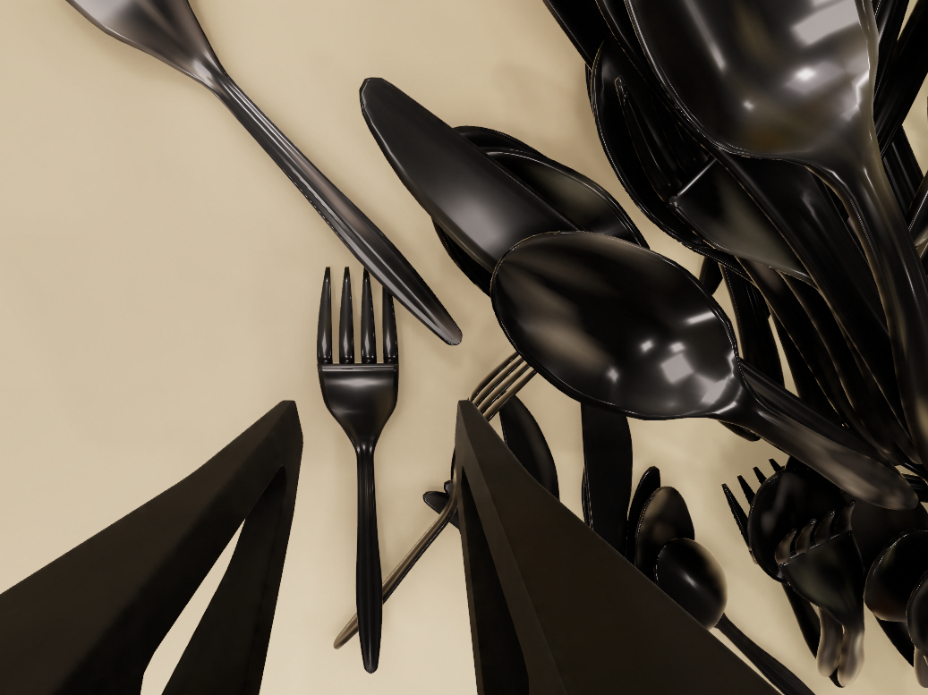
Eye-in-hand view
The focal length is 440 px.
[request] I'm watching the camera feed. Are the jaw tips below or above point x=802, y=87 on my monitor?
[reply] below
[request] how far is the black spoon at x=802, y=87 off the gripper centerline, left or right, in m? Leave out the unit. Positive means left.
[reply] -0.070
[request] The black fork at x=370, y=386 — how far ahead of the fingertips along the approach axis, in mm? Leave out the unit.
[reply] 23
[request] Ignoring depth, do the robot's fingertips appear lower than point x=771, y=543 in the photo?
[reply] nope
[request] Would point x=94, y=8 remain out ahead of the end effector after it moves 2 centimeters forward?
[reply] yep
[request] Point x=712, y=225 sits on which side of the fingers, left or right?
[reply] right
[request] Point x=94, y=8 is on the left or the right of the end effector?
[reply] left
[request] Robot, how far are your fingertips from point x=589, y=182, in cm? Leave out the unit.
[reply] 6.8
